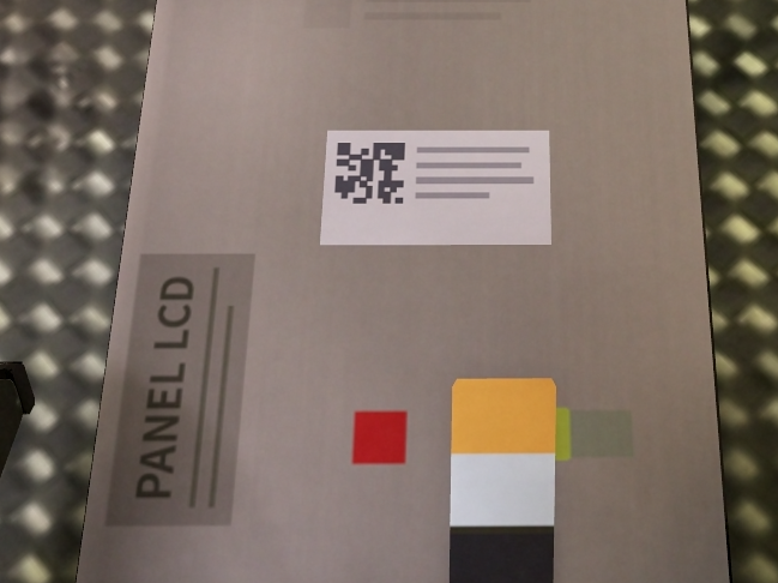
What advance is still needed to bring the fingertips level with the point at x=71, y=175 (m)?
0.032 m

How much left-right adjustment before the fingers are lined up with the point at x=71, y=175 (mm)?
47 mm left

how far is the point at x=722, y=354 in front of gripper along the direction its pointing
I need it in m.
0.014 m

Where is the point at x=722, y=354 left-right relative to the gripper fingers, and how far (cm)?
3.5 cm right

